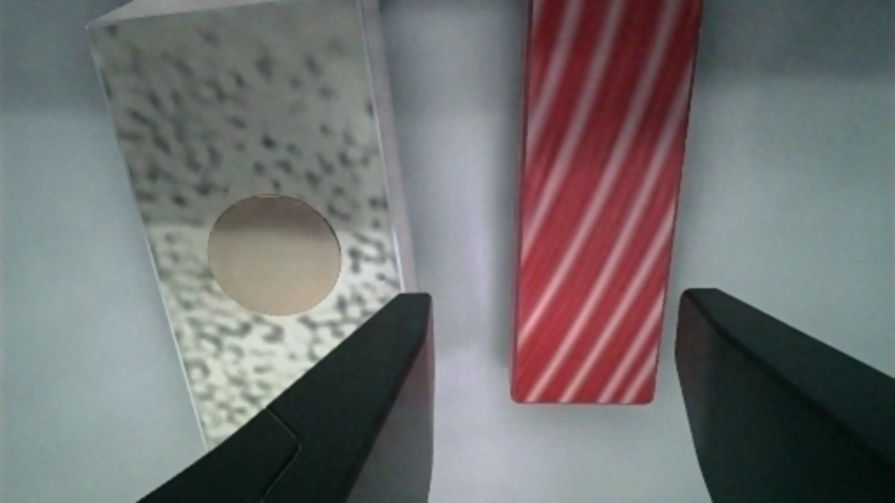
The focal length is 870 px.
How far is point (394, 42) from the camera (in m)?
0.14
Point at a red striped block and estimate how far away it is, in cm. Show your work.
Location: (602, 79)
Edges: (515, 197), (678, 204)
Apparent size = √((678 - 515)² + (204 - 197)²) = 163 px
True size ≈ 2.5 cm
Depth = focal length × true size / apparent size = 870 × 2.5 / 163 = 13.3 cm
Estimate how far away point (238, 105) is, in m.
0.12
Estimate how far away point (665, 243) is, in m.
0.14
